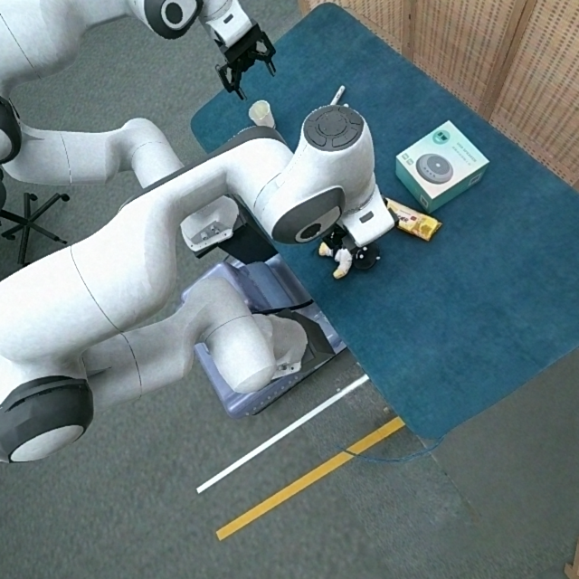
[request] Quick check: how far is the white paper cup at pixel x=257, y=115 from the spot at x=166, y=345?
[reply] Looks like 93.8 cm.
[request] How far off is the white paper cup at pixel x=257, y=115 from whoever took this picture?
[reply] It's 114.5 cm away.
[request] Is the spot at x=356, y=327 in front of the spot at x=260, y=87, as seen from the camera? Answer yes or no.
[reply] yes
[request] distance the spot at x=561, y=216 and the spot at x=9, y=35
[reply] approx 119.0 cm
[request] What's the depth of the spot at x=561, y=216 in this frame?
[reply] Close to 82.9 cm.
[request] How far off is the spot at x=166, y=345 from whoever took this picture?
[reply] Around 53.0 cm.
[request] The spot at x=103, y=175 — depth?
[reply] It's about 73.0 cm away.
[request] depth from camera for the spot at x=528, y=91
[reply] Looks like 116.7 cm.
